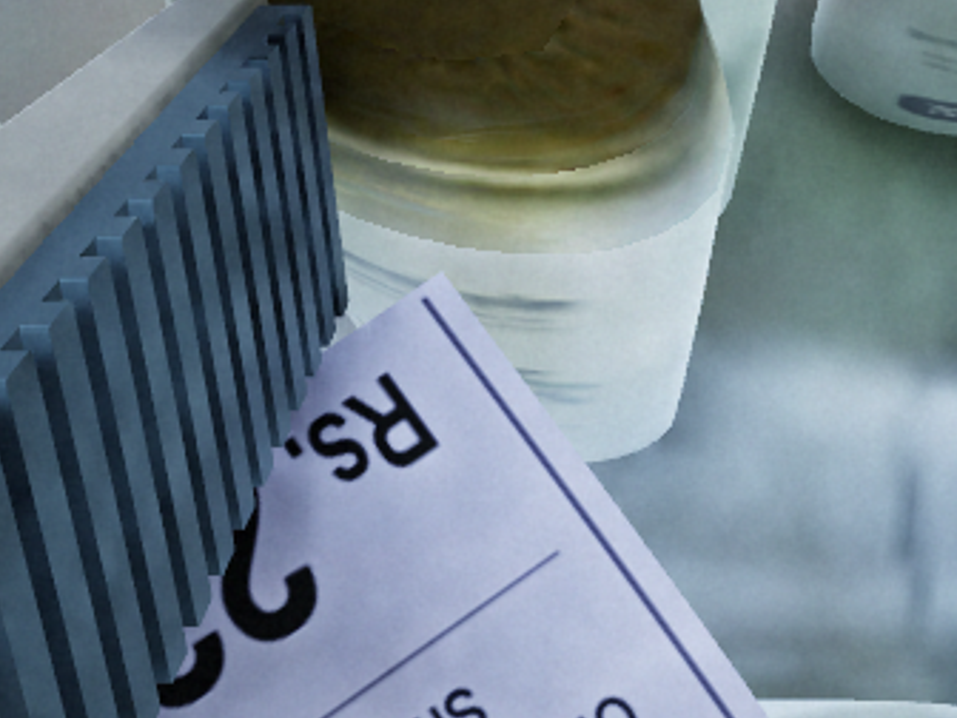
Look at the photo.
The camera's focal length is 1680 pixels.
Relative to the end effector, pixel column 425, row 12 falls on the left.
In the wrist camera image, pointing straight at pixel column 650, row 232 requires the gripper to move down.
